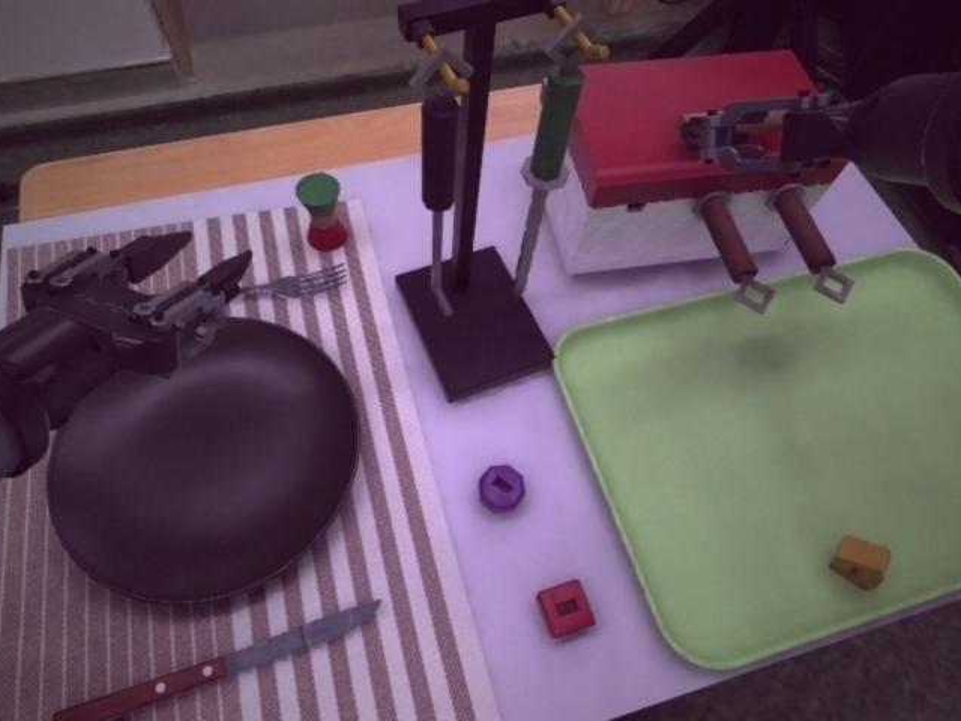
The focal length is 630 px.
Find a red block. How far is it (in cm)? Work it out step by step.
Pixel: (577, 594)
Edges: (542, 617), (588, 600)
Span in pixels = √((588 − 542)² + (617 − 600)²) = 49 px
Real span ≈ 3.2 cm
Distance from the camera = focal length × real span / span in pixels = 630 × 3.2 / 49 = 41.1 cm
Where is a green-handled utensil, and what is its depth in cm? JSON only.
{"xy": [545, 173], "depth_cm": 37.4}
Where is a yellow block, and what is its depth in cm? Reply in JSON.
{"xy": [870, 564], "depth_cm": 41.0}
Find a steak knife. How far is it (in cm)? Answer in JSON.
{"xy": [129, 697], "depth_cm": 37.5}
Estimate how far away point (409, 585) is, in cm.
42.3
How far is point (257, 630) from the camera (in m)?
0.406
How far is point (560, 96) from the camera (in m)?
0.328
